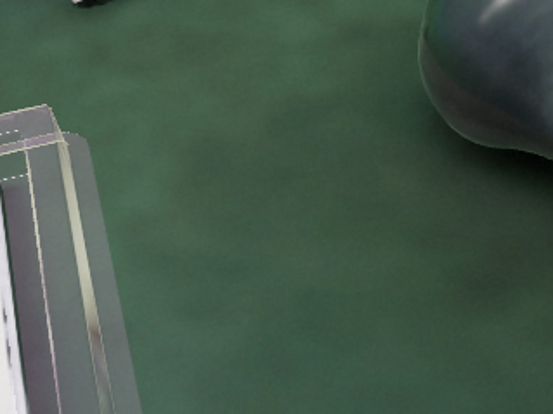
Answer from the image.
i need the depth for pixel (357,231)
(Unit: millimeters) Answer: 278 mm.
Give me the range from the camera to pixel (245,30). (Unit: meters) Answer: 0.343 m.
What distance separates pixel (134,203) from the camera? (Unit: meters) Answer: 0.290 m.
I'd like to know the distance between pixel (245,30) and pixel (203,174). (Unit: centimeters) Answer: 7.0 cm.
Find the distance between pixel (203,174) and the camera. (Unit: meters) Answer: 0.297 m.
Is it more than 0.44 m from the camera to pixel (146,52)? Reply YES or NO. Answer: NO.
